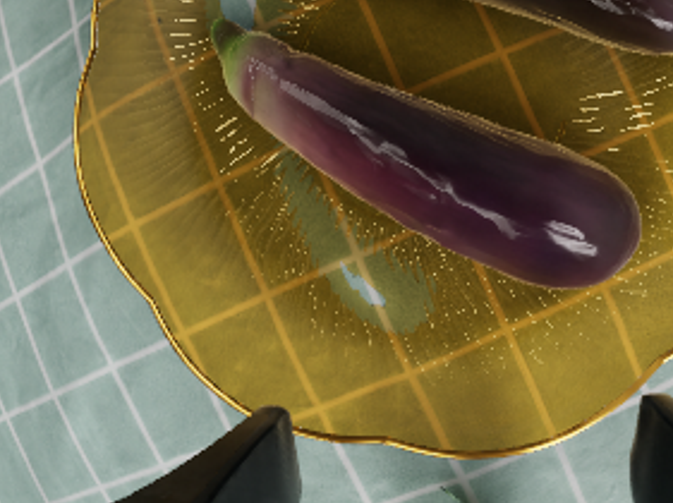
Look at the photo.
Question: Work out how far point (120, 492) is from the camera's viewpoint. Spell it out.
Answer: Ten inches.

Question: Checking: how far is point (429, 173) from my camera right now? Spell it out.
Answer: Seven inches.

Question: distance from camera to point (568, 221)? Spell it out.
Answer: Six inches.

